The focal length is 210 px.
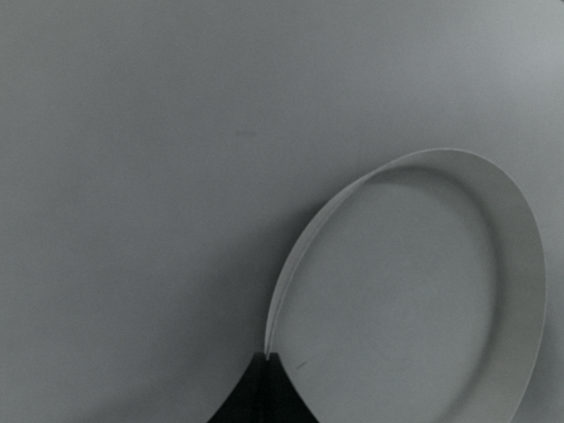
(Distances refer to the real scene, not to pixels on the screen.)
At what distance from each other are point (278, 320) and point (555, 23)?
0.364m

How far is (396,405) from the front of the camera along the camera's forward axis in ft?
0.443

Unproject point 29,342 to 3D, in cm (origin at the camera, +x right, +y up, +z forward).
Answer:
(-10.5, -5.3, 8.4)

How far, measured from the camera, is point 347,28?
126 millimetres

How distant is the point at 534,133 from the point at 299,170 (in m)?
0.243

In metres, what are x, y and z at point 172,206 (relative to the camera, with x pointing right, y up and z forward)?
(-0.054, 0.003, 0.099)

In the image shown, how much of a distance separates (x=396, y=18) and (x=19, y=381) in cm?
27.6

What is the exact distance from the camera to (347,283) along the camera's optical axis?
0.371ft

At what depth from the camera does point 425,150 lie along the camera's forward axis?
96mm

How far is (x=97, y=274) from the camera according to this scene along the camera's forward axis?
0.091 m

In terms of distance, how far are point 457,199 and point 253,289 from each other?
135 mm

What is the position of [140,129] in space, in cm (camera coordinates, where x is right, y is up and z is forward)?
(-6.5, 3.8, 9.1)

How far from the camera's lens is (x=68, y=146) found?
83 millimetres

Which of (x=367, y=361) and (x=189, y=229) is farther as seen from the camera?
(x=367, y=361)

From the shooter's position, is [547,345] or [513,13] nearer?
[513,13]

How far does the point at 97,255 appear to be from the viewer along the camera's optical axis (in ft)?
0.295

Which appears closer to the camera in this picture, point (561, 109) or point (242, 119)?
point (242, 119)

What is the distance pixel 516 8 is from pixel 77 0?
12.47 inches

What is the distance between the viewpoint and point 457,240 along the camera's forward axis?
14.1 centimetres

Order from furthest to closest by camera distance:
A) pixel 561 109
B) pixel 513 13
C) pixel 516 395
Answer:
1. pixel 561 109
2. pixel 513 13
3. pixel 516 395

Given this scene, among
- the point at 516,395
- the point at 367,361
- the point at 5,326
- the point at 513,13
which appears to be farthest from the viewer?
the point at 513,13

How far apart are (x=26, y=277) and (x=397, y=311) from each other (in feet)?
0.586

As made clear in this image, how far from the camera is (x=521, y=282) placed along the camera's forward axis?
5.94 inches
